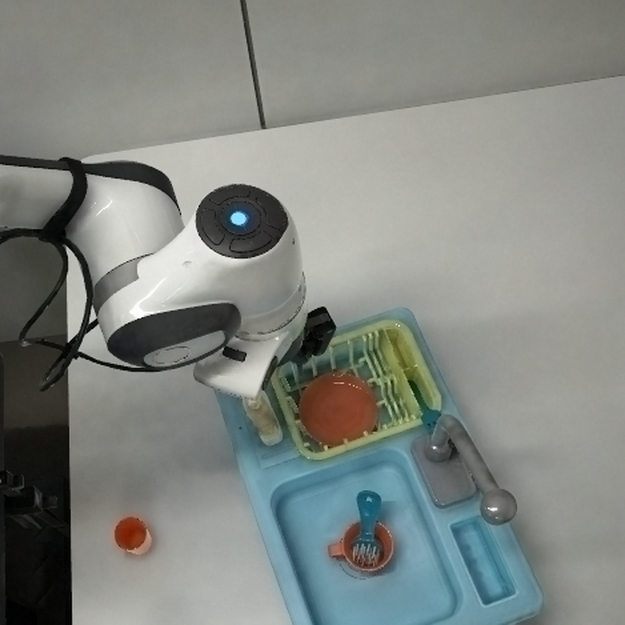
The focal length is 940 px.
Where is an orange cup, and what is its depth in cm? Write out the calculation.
Pixel: (139, 537)
Edges: (116, 526), (150, 543)
Apparent span = √((150 - 116)² + (543 - 526)²) = 38 px
Actual span ≈ 4.8 cm
Depth = focal length × actual span / apparent span = 940 × 4.8 / 38 = 118.7 cm
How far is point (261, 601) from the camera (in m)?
1.152
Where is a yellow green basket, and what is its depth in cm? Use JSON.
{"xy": [396, 353], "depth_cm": 119.6}
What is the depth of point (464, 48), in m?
1.313
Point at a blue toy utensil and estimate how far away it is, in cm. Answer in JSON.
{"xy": [360, 548], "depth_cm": 109.8}
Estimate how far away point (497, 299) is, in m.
1.271
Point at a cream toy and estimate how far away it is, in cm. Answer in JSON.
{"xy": [269, 437], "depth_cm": 108.6}
